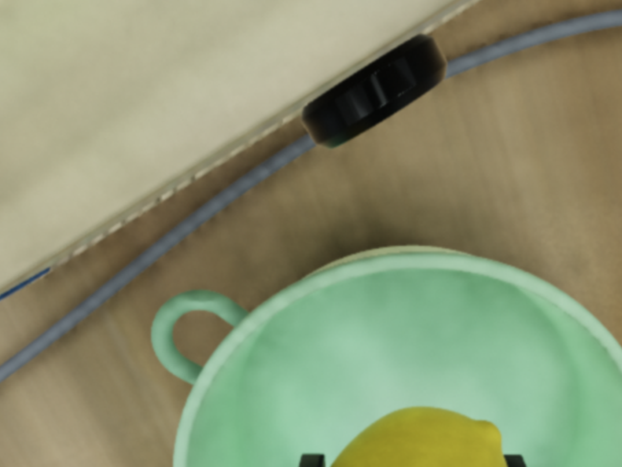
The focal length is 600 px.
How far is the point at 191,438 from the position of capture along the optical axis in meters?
0.19

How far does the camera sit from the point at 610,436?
20.0cm

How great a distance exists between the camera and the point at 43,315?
0.24 meters

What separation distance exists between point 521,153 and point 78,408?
20.1 centimetres

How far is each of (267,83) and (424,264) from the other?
0.295 ft

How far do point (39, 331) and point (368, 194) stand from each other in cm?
13.9

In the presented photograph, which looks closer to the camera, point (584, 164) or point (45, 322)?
point (584, 164)

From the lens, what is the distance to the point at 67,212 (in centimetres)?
10.4

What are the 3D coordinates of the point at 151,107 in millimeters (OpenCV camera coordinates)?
(-25, -20, 99)

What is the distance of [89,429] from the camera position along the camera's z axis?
0.25 metres

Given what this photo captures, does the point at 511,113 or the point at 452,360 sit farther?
the point at 452,360

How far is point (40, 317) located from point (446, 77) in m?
0.18

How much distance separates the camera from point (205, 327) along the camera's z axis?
0.24m

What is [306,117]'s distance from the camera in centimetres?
12.3

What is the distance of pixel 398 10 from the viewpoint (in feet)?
0.30

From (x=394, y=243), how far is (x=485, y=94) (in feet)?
0.21

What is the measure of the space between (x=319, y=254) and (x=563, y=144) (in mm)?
99

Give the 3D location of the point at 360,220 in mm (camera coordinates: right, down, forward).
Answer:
(19, -5, 224)

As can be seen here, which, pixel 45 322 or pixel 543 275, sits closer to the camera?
pixel 543 275

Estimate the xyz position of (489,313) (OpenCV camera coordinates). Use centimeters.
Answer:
(6.9, 3.1, 22.5)

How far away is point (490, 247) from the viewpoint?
0.22m
